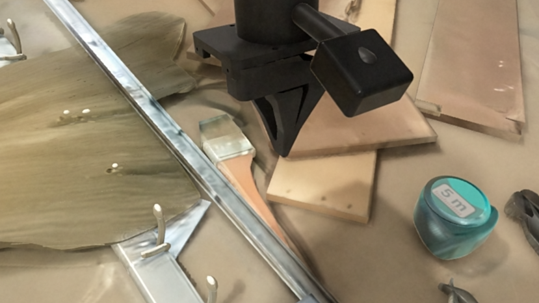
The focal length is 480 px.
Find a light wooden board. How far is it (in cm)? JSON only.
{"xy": [344, 179], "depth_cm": 43.8}
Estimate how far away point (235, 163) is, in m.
0.435
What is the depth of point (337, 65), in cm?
25.1
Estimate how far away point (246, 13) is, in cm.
30.1
